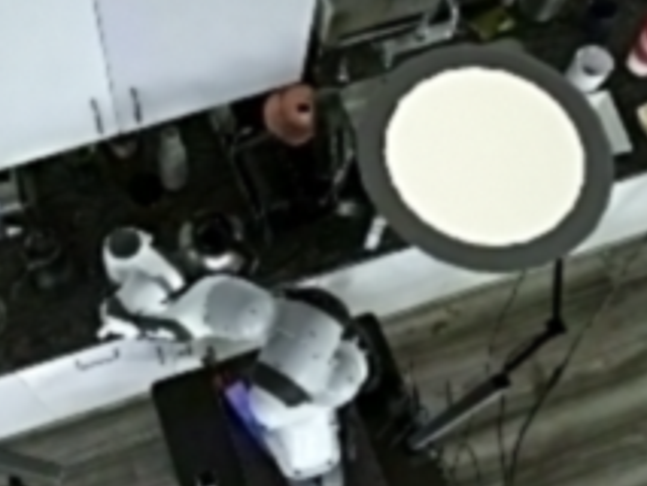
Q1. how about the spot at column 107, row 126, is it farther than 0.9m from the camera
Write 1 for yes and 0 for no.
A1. 1

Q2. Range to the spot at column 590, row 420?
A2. 3.24m

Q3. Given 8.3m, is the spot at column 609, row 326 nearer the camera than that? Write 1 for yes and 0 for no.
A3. 1

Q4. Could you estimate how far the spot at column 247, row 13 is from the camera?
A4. 1.69m

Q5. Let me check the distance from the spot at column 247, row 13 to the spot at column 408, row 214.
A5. 1.05m

